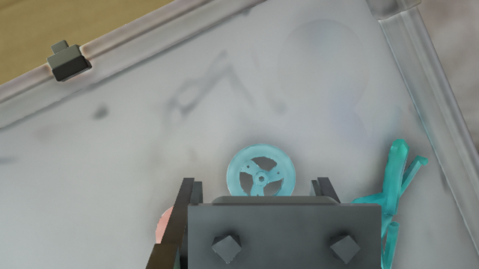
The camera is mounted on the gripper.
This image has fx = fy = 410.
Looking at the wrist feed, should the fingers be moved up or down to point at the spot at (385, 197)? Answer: down
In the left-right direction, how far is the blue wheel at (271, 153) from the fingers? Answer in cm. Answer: right by 0.8
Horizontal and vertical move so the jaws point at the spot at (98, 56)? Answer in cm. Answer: left by 6.7 and up by 4.5
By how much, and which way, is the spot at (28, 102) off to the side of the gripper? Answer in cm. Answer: left by 9.8
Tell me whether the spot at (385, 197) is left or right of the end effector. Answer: right
